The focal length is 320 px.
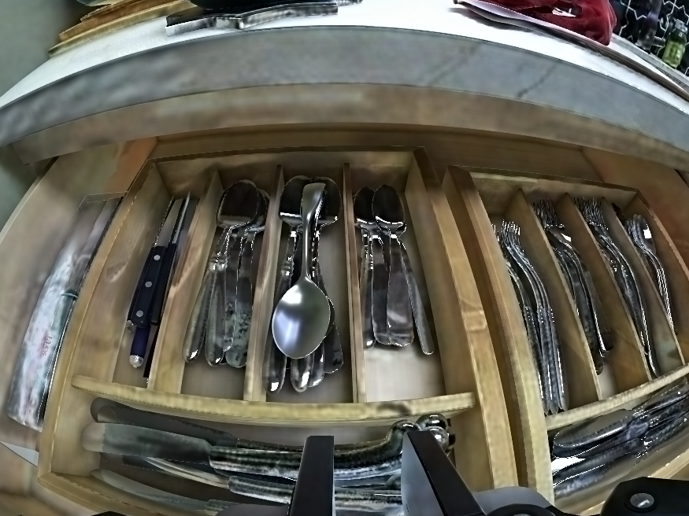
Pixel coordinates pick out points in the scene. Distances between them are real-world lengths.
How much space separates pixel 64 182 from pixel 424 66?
1.159 feet

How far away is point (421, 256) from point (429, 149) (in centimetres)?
20.4

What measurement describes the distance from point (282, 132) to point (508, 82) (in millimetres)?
348

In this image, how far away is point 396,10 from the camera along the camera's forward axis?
166 millimetres

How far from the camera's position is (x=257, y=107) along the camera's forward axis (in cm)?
20.0

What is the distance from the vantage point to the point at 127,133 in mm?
204

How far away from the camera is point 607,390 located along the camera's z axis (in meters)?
0.204

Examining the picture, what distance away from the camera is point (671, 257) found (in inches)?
9.27

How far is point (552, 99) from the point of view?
6.23 inches

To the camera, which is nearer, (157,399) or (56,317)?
(157,399)

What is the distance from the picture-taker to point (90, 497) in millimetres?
107

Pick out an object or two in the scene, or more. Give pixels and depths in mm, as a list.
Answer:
- table knife (134, 436): 153 mm
- spoon (233, 205): 299 mm
- small wooden board (148, 3): 204 mm
- star-shaped trivet (231, 20): 129 mm

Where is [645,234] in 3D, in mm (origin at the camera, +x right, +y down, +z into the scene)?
(371, -24, 271)

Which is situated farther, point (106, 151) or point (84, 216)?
point (106, 151)

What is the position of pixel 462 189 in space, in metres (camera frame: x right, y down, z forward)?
(0.106, -0.061, 0.269)

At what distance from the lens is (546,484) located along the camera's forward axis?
126 millimetres

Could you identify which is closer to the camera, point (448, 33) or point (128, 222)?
point (448, 33)

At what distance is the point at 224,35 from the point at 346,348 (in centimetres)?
22.2
